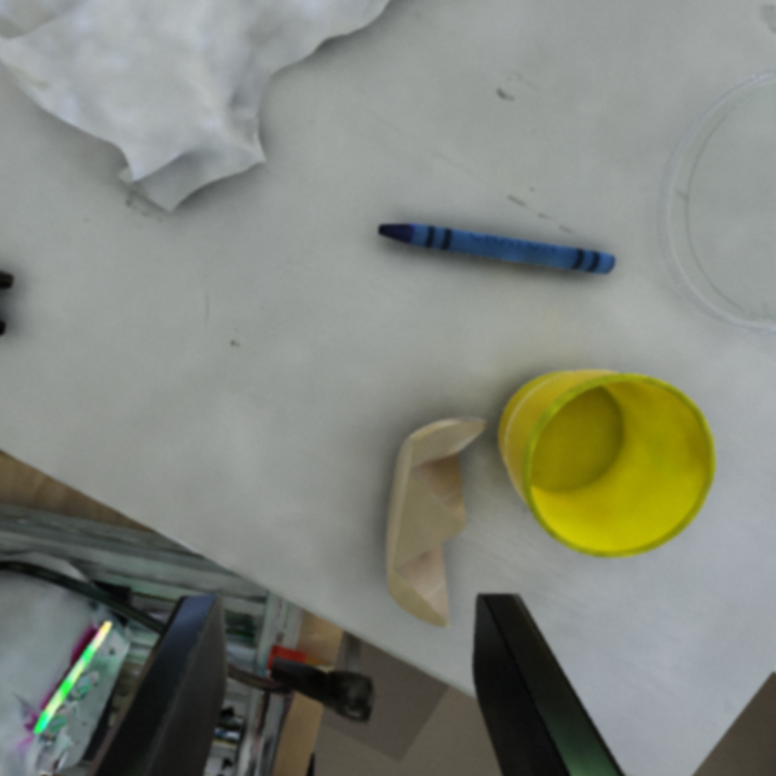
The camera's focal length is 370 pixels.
[INFO] vertical TCP jog to the blue crayon in wrist frame (millimeters): up by 85
[INFO] lateral and vertical TCP move to pixel [433, 51] (millimeters): right by 30 / up by 152
[INFO] required lateral move for the yellow cup at [573, 466]: right
